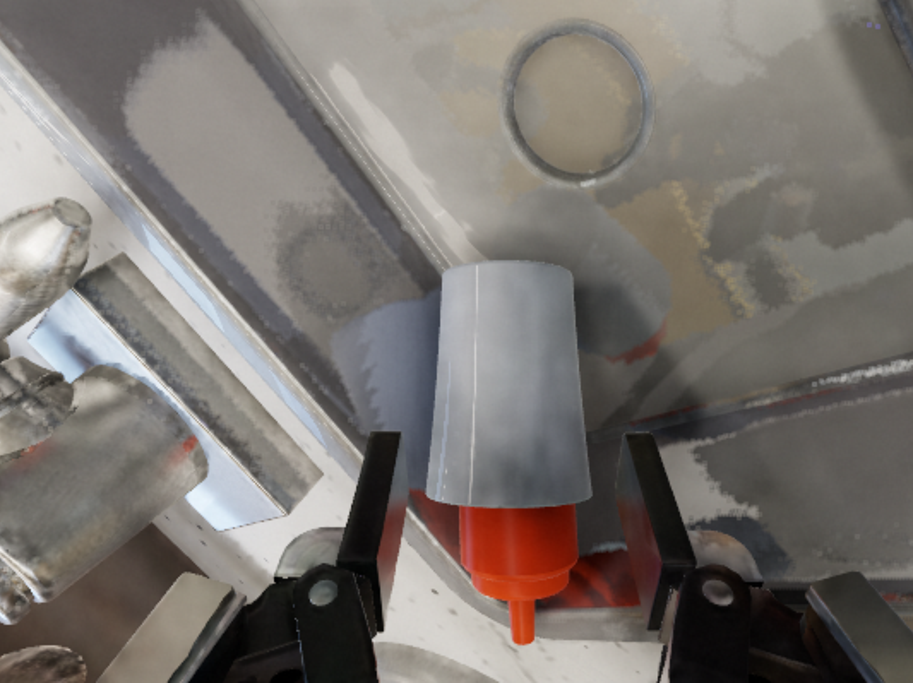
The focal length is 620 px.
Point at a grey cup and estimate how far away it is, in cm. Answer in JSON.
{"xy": [506, 413], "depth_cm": 16.1}
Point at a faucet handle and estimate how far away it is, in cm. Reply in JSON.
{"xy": [52, 264], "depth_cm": 13.7}
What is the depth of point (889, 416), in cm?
15.5
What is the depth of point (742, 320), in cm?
17.7
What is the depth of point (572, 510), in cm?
17.7
